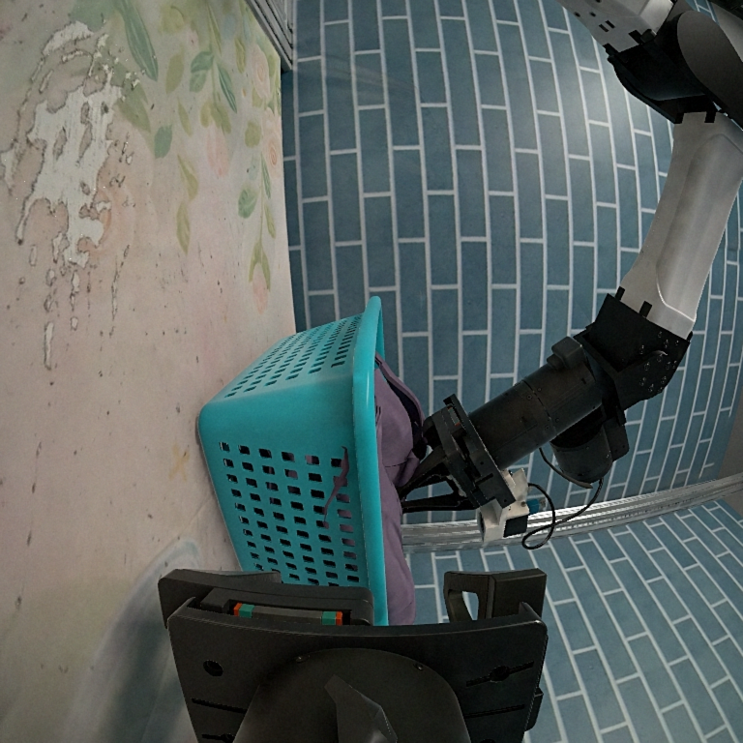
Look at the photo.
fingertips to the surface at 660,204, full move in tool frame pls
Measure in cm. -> 23.7 cm to the right, 24.7 cm up, 2.4 cm forward
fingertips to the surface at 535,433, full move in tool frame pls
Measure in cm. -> 13.3 cm to the right, 7.2 cm up, 9.8 cm forward
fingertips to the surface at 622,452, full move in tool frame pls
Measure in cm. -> 24.6 cm to the right, 4.7 cm up, 13.1 cm forward
